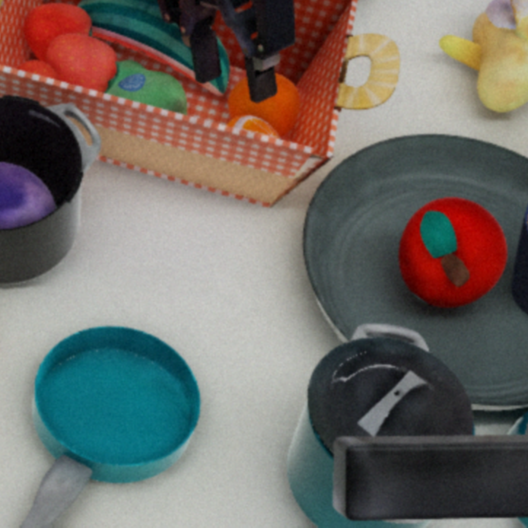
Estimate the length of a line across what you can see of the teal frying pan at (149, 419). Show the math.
True size ≈ 11.0 cm
Opposite edges: (33, 423), (189, 439)
Size in the image = √((189 - 33)² + (439 - 423)²) = 157 px
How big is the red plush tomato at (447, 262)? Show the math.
True size ≈ 8.0 cm
Opposite edges: (427, 303), (476, 204)
Size in the image = √((476 - 427)² + (303 - 204)²) = 110 px
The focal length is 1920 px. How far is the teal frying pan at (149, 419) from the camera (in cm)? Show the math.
Distance from the camera = focal length · true size / size in the image = 1920 · 11.0 / 157 = 134.5 cm
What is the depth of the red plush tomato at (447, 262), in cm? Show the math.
Distance from the camera = focal length · true size / size in the image = 1920 · 8.0 / 110 = 139.6 cm
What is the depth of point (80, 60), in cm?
143.7
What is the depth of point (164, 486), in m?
1.295
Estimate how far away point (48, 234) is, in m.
1.331
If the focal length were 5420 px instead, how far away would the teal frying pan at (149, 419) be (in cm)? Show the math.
Distance from the camera = focal length · true size / size in the image = 5420 · 11.0 / 157 = 379.7 cm
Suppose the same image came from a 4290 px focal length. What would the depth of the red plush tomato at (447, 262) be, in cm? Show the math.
Distance from the camera = focal length · true size / size in the image = 4290 · 8.0 / 110 = 312.0 cm
